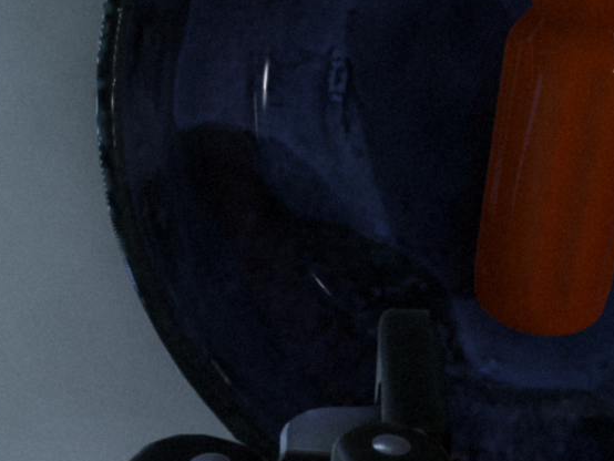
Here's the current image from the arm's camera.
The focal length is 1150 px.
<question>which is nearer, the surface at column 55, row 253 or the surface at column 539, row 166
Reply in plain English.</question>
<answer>Should be the surface at column 539, row 166.</answer>
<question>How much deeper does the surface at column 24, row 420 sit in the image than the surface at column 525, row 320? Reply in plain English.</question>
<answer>Approximately 56 mm.</answer>
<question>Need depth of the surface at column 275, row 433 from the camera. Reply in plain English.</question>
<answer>229 mm from the camera.</answer>
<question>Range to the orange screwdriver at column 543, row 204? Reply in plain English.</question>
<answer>It's roughly 233 mm from the lens.</answer>
